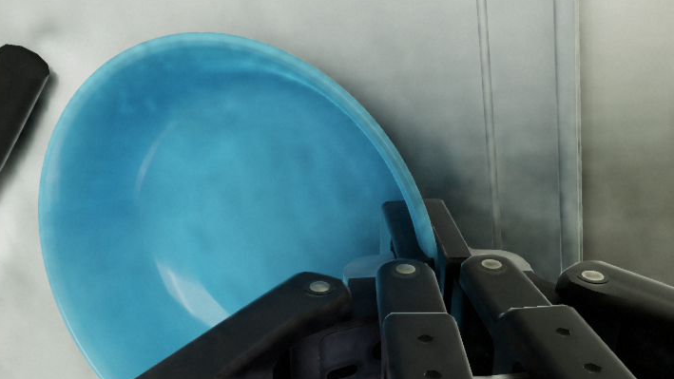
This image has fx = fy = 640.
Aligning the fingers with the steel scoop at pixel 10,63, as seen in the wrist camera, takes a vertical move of 34 millimetres up.
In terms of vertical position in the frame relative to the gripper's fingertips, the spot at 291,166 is further up.
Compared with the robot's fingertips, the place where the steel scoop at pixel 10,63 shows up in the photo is higher.
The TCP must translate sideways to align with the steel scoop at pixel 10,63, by 126 millimetres to the left.
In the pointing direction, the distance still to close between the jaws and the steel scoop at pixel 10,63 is 64 millimetres.
